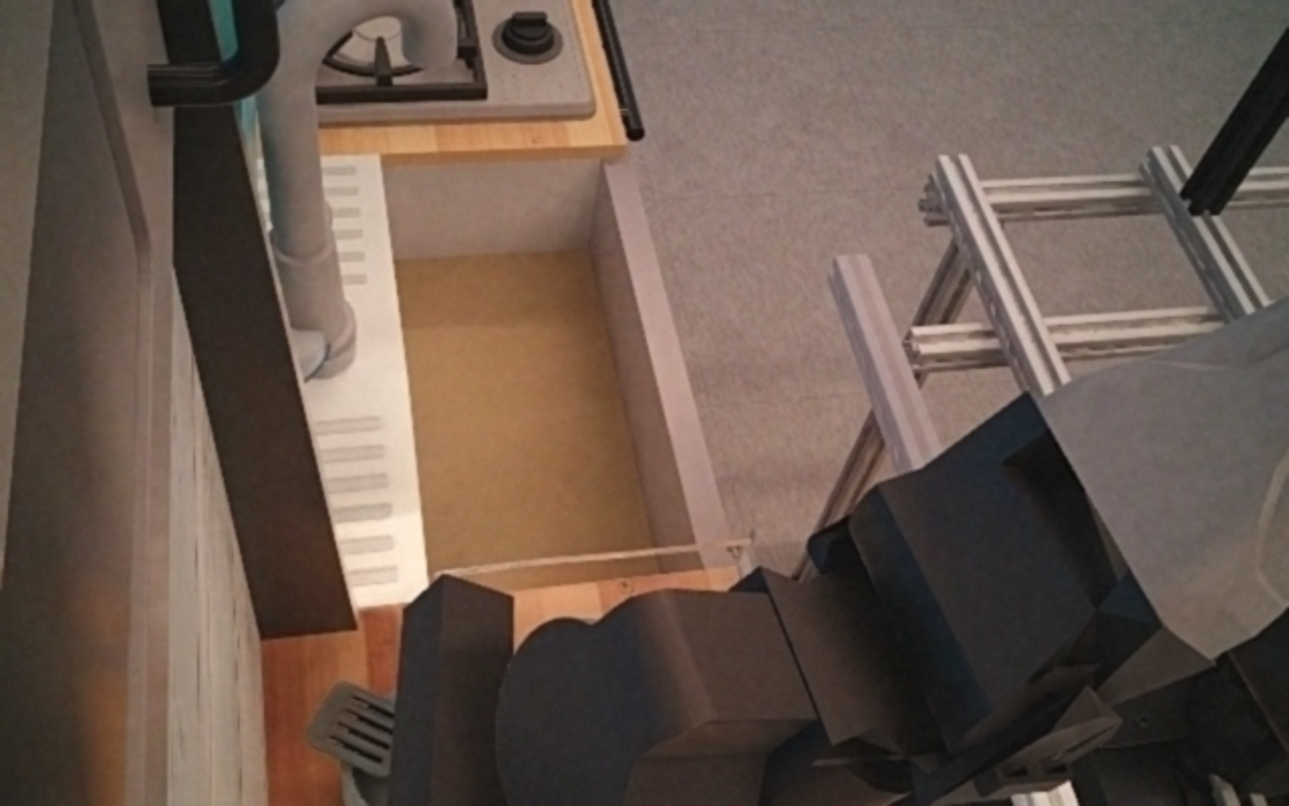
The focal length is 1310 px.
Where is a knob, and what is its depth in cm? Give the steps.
Position in the image: (528, 31)
Opposite edges: (502, 34), (553, 34)
Size in the image = 553 - 502 = 51 px
Real size ~ 3.5 cm
Distance = focal length * real size / size in the image = 1310 * 3.5 / 51 = 89.9 cm
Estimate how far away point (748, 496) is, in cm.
135.0
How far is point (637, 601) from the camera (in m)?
0.313
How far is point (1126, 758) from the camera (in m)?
0.593
